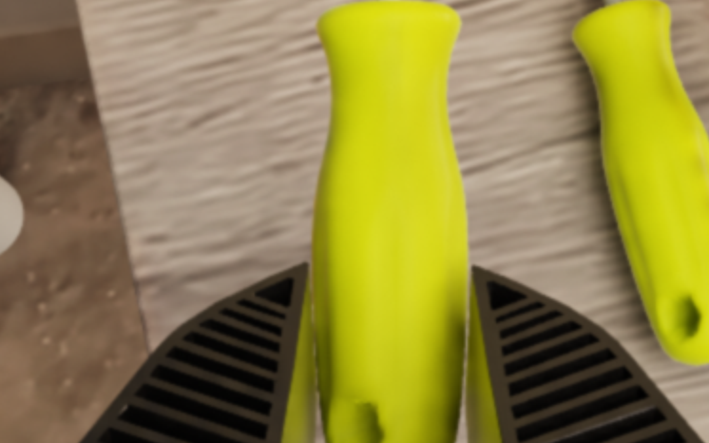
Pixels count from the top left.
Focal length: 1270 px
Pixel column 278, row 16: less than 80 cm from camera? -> yes
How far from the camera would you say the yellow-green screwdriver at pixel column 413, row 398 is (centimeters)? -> The depth is 15.2 cm.
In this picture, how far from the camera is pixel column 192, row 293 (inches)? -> The camera is 12.3 in from pixel column 192, row 293.
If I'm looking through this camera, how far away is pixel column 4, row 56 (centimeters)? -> 97.4 cm from the camera.
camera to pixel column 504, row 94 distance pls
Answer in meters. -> About 0.326 m.
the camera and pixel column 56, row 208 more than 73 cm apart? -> yes
